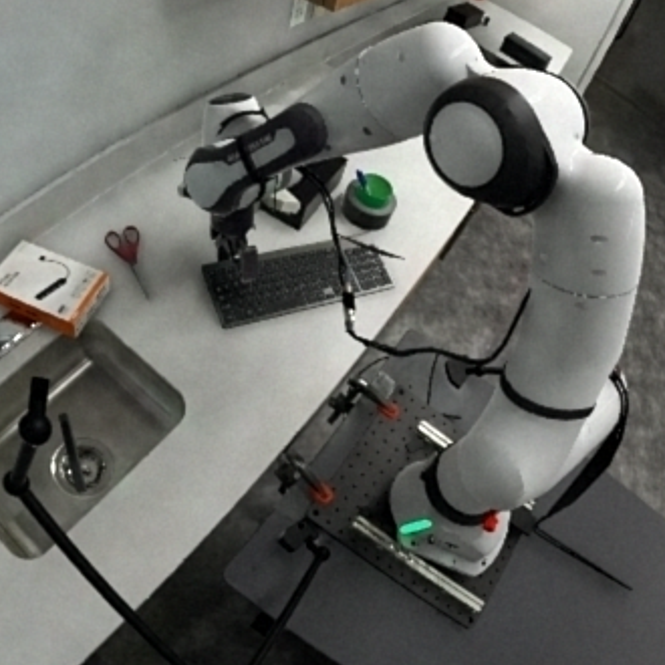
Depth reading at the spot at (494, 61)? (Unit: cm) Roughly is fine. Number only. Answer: 180
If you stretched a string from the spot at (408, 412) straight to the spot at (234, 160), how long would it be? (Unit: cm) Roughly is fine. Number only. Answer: 56
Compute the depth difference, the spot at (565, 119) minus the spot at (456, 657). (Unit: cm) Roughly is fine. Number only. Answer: -35
